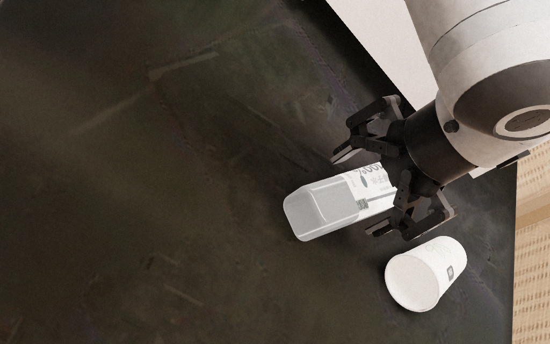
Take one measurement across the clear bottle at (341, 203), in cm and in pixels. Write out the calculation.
Physical size ≈ 5.7 cm
Edges: (331, 176), (350, 224)
Size in pixels = sqrt((350 - 331)^2 + (224 - 176)^2) = 52 px
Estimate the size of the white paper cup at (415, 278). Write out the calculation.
Physical size ≈ 9.9 cm
Edges: (397, 302), (448, 236)
Size in pixels = sqrt((448 - 397)^2 + (302 - 236)^2) = 83 px
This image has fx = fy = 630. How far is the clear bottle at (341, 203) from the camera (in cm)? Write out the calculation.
Distance = focal length * physical size / size in pixels = 630 * 5.7 / 52 = 69.1 cm
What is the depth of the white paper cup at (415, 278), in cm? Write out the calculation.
Distance = focal length * physical size / size in pixels = 630 * 9.9 / 83 = 75.1 cm
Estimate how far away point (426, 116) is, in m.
0.58
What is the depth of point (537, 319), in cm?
138.1
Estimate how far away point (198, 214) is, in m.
0.62
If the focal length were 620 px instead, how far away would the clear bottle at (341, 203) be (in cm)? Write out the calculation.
Distance = focal length * physical size / size in pixels = 620 * 5.7 / 52 = 68.0 cm
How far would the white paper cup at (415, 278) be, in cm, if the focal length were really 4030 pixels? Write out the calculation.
Distance = focal length * physical size / size in pixels = 4030 * 9.9 / 83 = 480.7 cm
